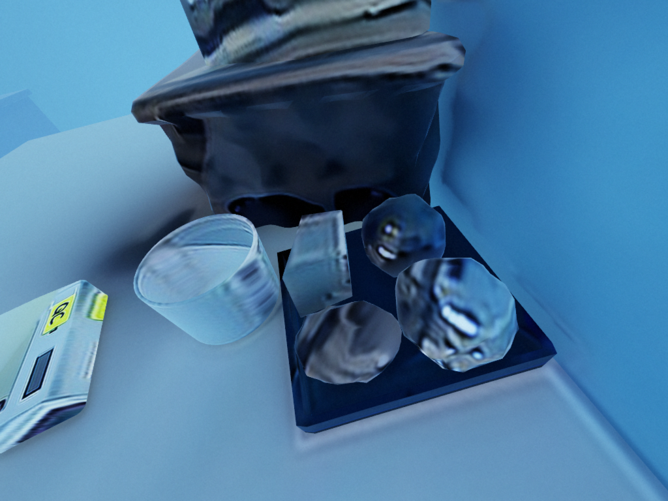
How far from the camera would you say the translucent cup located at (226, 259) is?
18.6 cm

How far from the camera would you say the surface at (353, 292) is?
15.8 cm

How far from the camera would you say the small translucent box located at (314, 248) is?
13.0 cm

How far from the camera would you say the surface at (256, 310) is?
14.6 cm

